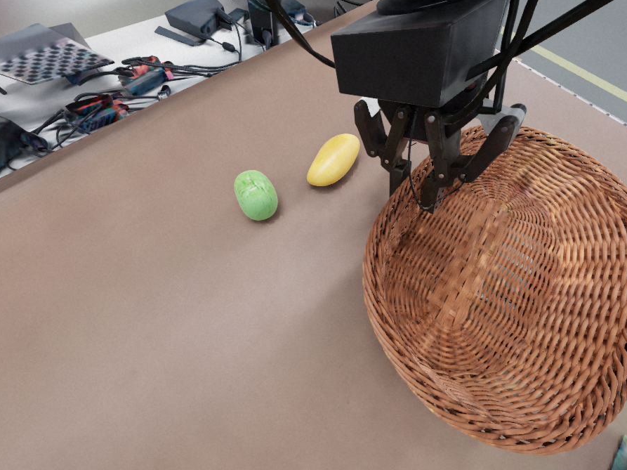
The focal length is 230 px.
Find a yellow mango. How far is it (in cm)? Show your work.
Position in the image: (335, 157)
Opposite edges: (318, 186), (349, 134)
Size in pixels = √((349 − 318)² + (186 − 134)²) = 61 px
Actual size ≈ 11.0 cm
Depth = focal length × actual size ÷ size in pixels = 230 × 11.0 ÷ 61 = 41.5 cm
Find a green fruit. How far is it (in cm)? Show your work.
Position in the image: (256, 204)
Opposite edges: (244, 171), (267, 217)
Size in pixels = √((267 − 244)² + (217 − 171)²) = 51 px
Actual size ≈ 8.0 cm
Depth = focal length × actual size ÷ size in pixels = 230 × 8.0 ÷ 51 = 36.1 cm
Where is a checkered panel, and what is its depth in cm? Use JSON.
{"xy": [27, 50], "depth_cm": 46.1}
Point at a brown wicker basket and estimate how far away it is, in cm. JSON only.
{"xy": [547, 180], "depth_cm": 29.7}
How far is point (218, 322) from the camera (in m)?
0.337
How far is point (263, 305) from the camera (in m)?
0.347
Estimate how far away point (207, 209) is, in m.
0.405
